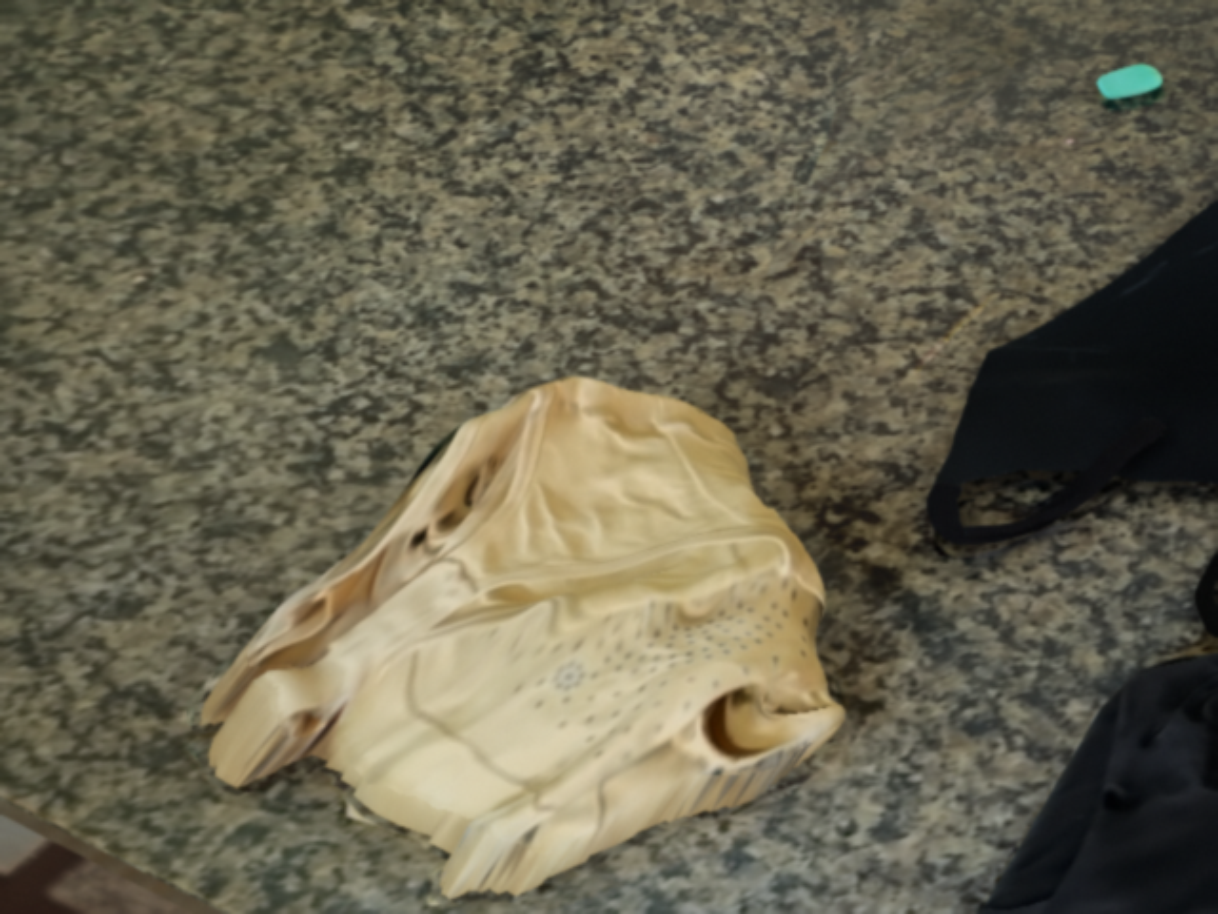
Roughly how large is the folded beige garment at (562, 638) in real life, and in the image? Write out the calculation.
True span ≈ 21.7 cm
Edges: (342, 775), (774, 508)
Apparent span = √((774 - 342)² + (775 - 508)²) = 508 px
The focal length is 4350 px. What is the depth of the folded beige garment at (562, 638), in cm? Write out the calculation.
Depth = focal length × true span / apparent span = 4350 × 21.7 / 508 = 185.8 cm
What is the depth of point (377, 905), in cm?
178.7
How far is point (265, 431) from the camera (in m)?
2.100
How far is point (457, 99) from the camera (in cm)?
232.6
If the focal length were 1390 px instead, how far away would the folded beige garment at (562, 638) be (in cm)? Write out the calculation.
Depth = focal length × true span / apparent span = 1390 × 21.7 / 508 = 59.4 cm
